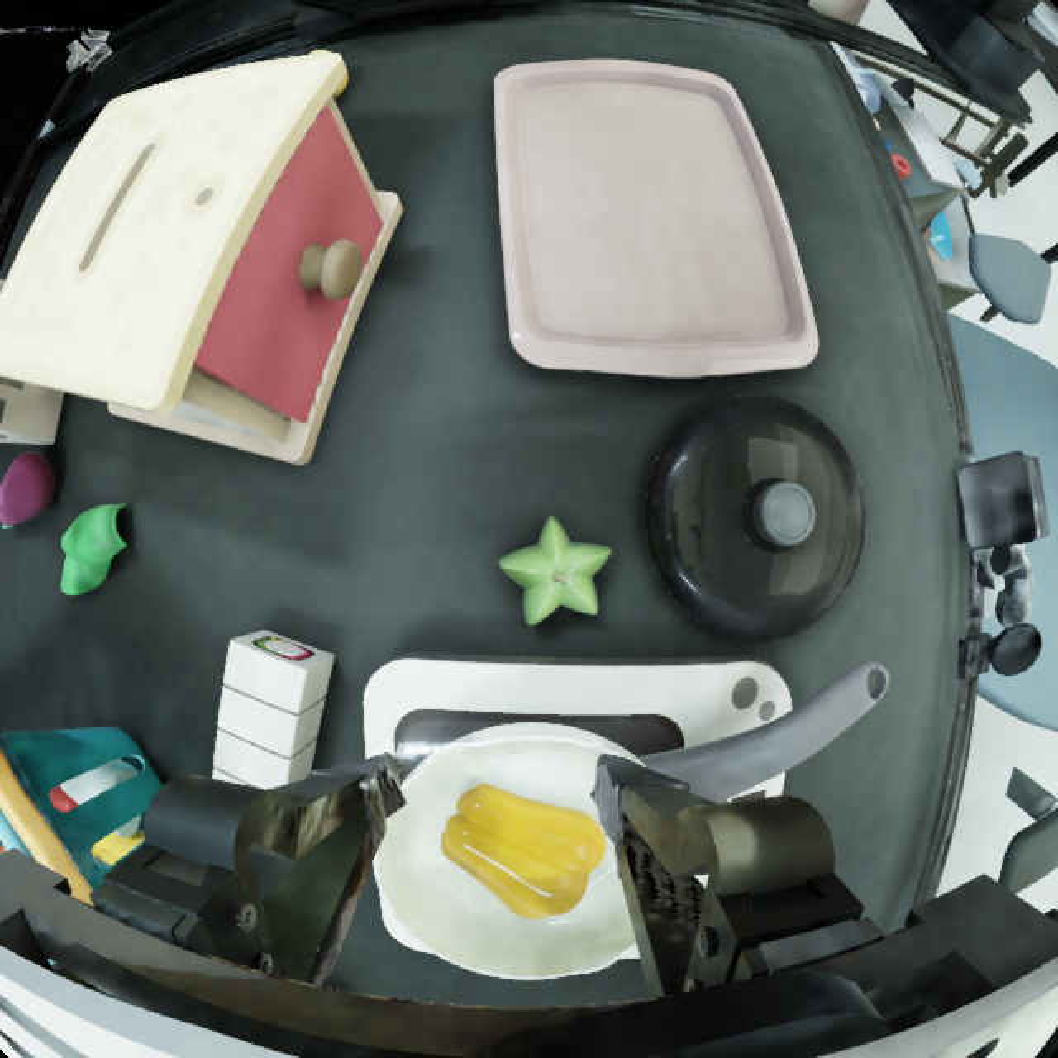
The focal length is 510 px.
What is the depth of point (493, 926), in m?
0.171
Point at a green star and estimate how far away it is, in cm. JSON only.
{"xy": [557, 579], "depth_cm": 19.1}
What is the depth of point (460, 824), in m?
0.163
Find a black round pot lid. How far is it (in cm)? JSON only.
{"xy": [791, 554], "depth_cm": 20.7}
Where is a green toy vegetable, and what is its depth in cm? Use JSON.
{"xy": [86, 541], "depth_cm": 21.1}
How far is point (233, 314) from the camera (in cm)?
13.9
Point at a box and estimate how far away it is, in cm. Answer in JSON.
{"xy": [144, 281], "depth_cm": 12.0}
